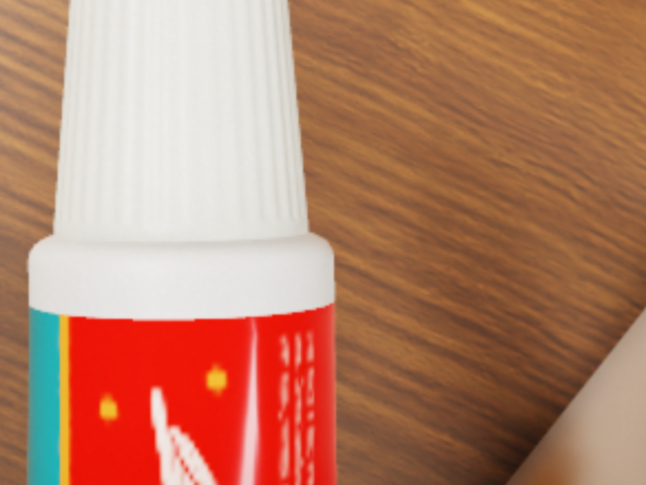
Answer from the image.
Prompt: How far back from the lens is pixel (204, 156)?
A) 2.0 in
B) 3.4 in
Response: B

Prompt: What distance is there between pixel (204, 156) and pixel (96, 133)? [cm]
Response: 0.8 cm

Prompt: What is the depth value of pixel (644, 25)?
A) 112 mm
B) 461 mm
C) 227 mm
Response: C

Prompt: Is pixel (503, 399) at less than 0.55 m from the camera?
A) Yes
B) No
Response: A

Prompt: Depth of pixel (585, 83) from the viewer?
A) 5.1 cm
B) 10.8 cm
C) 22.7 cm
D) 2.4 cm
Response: C

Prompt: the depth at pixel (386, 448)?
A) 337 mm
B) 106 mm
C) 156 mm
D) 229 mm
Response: D

